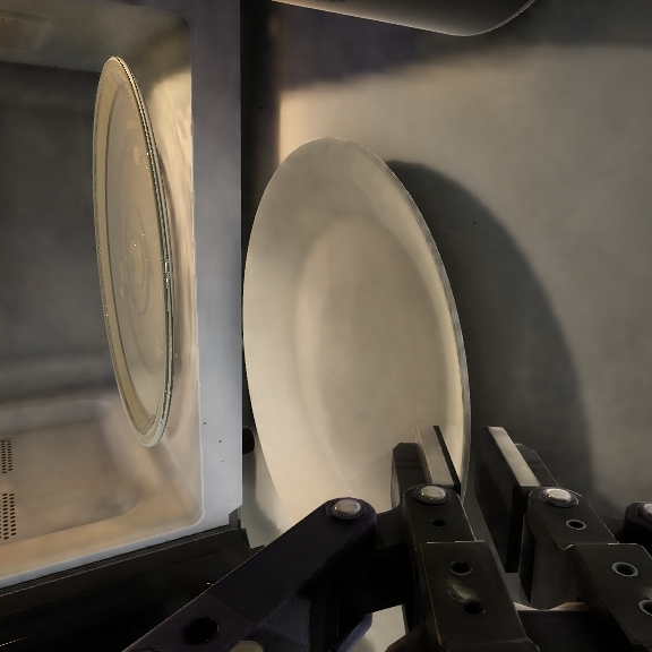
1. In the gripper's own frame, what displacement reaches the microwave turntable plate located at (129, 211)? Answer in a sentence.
In the end effector's own frame, reaching the microwave turntable plate located at (129, 211) takes a move of 18.9 centimetres to the left, 6.2 centimetres up and 27.6 centimetres forward.
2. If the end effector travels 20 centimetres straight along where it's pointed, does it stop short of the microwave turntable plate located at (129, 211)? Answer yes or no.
yes
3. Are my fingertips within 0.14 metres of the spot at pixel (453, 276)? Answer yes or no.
yes
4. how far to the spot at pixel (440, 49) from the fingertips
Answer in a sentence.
The spot at pixel (440, 49) is located 13.2 centimetres from the end effector's fingertips.
